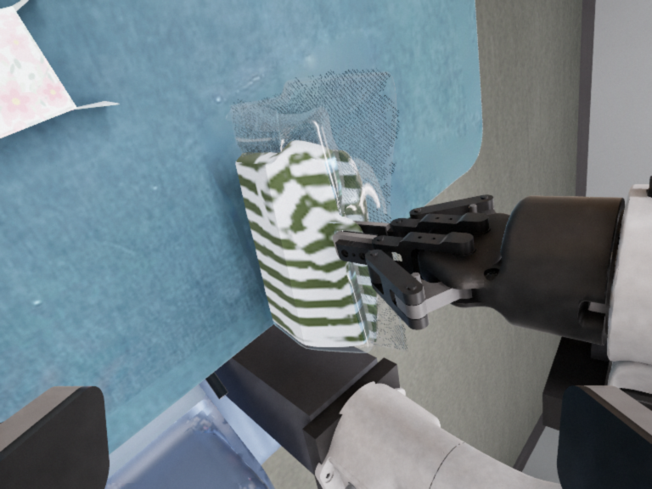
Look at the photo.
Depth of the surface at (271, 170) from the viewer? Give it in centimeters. 29.6 cm
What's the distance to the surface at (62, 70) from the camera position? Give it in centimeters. 27.7 cm
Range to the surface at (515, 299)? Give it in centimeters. 20.0 cm
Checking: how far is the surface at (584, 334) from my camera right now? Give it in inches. 7.5 in
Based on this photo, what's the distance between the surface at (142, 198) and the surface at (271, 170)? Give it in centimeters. 11.8 cm
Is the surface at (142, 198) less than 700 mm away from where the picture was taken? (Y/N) Y
